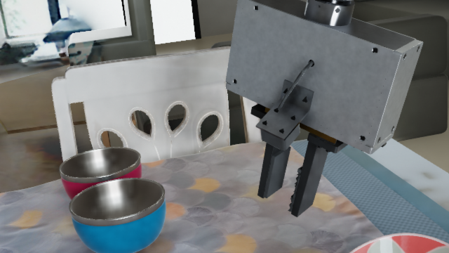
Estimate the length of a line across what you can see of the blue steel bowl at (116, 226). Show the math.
Real span ≈ 11.5 cm
Edges: (71, 215), (165, 215)
Span in pixels = 165 - 71 = 94 px
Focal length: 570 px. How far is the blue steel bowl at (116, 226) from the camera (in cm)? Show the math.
Distance = focal length · real span / span in pixels = 570 · 11.5 / 94 = 69.7 cm
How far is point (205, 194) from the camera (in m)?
0.87
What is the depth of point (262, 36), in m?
0.46
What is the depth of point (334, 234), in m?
0.72
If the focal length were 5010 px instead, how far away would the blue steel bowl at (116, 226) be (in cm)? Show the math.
Distance = focal length · real span / span in pixels = 5010 · 11.5 / 94 = 612.9 cm
